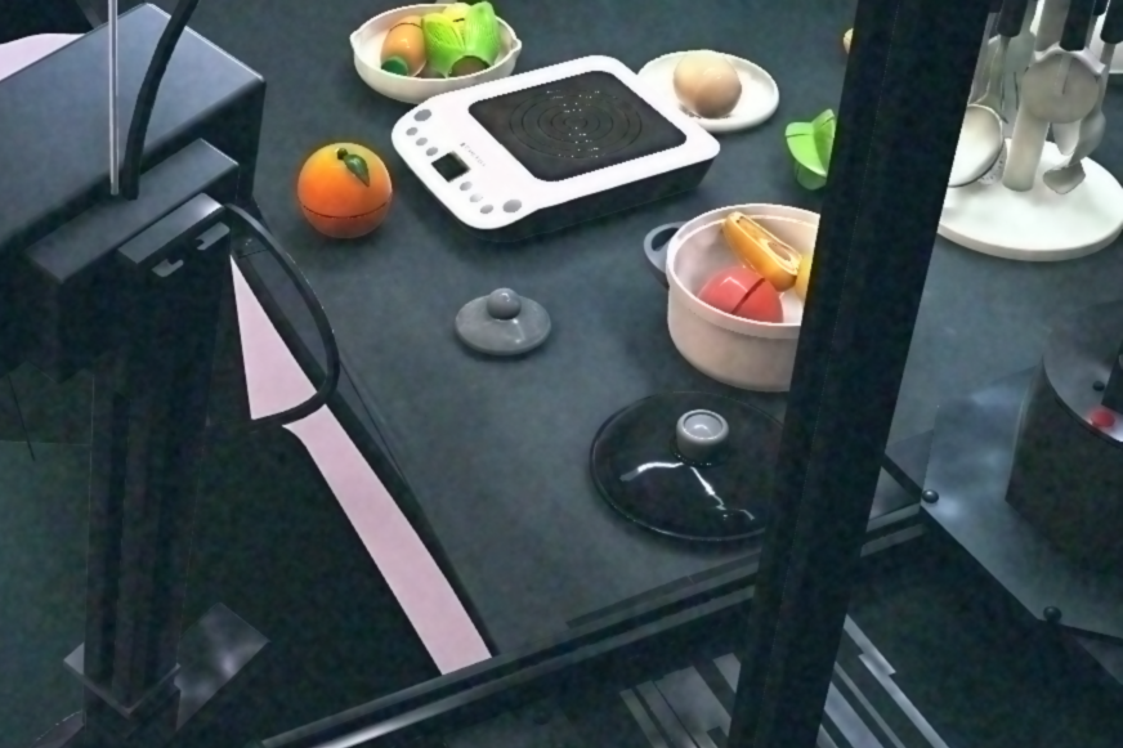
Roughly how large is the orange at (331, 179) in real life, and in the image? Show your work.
Real size ≈ 5.7 cm
Opposite edges: (298, 179), (390, 179)
Apparent size = 390 - 298 = 92 px
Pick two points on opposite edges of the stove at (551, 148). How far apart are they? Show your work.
Real size ≈ 18.8 cm
Opposite edges: (420, 182), (684, 114)
Apparent size = √((684 - 420)² + (182 - 114)²) = 273 px
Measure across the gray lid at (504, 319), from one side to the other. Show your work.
Real size ≈ 3.9 cm
Opposite edges: (488, 354), (517, 295)
Apparent size = √((517 - 488)² + (354 - 295)²) = 66 px
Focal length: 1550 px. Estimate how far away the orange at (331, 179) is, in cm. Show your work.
Depth = focal length × real size / apparent size = 1550 × 5.7 / 92 = 96.0 cm
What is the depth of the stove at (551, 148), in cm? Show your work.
Depth = focal length × real size / apparent size = 1550 × 18.8 / 273 = 106.7 cm
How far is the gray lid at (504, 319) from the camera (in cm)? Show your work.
Depth = focal length × real size / apparent size = 1550 × 3.9 / 66 = 91.6 cm
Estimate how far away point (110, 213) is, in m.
0.35
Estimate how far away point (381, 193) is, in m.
0.97
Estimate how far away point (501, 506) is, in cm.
80.9
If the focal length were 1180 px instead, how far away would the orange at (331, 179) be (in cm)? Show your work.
Depth = focal length × real size / apparent size = 1180 × 5.7 / 92 = 73.1 cm
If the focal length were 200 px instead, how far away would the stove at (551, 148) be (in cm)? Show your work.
Depth = focal length × real size / apparent size = 200 × 18.8 / 273 = 13.8 cm
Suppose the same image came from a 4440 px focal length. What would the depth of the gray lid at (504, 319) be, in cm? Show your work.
Depth = focal length × real size / apparent size = 4440 × 3.9 / 66 = 262.4 cm
